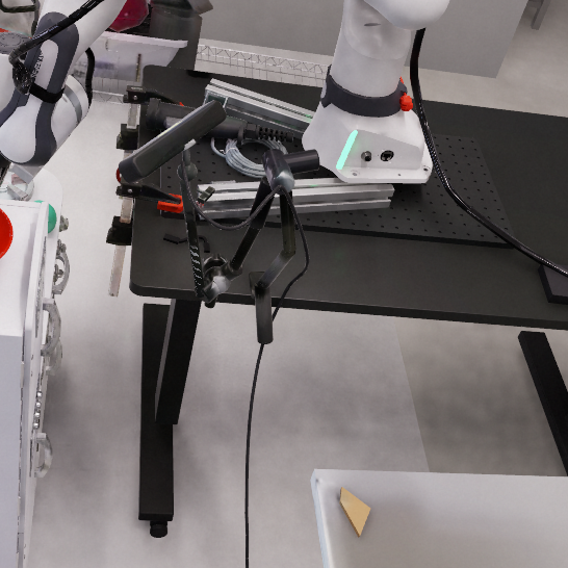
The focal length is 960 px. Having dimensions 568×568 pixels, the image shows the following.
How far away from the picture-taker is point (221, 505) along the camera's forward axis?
6.627 ft

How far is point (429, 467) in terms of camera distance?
220.8 cm

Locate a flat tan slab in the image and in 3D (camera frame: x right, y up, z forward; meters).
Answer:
(349, 507), at (0.083, -0.285, 1.223)

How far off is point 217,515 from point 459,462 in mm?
599

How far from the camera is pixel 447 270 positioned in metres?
1.549

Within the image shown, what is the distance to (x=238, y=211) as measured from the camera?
151.2 cm

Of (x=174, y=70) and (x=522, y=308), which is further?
(x=174, y=70)

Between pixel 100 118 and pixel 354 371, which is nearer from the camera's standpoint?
pixel 354 371

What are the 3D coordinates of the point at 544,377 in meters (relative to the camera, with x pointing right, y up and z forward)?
(0.650, -0.232, 2.397)

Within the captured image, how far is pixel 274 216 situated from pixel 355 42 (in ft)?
0.987

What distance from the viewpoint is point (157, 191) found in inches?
58.56

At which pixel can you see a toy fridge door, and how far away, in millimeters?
(50, 305), 1450 millimeters

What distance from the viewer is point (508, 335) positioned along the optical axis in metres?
2.589

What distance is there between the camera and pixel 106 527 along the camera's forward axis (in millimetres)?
1926

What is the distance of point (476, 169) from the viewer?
69.13 inches

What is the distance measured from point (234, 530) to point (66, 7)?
1.132 metres

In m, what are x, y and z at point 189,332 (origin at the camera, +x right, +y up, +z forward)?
(-0.183, -0.094, 1.864)

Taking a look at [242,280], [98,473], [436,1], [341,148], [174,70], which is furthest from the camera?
[98,473]

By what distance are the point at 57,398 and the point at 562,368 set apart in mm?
1305
